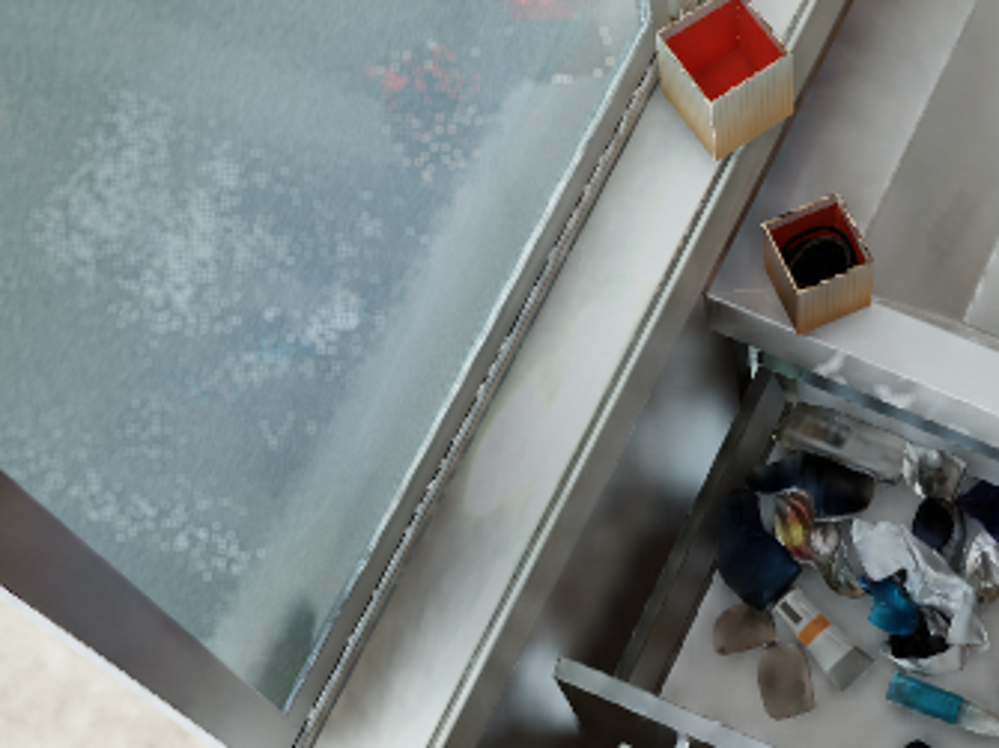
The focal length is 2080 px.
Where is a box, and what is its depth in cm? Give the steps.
Position in the image: (735, 105)
Edge pixels: (689, 13), (763, 130)
Span in the image = sqrt((763 - 689)^2 + (130 - 13)^2) = 138 px
Actual span: about 10.3 cm
Distance = focal length * actual span / span in the image = 2080 * 10.3 / 138 = 155.2 cm
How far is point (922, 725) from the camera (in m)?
1.792
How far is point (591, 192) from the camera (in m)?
1.518
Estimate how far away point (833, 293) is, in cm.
158.0
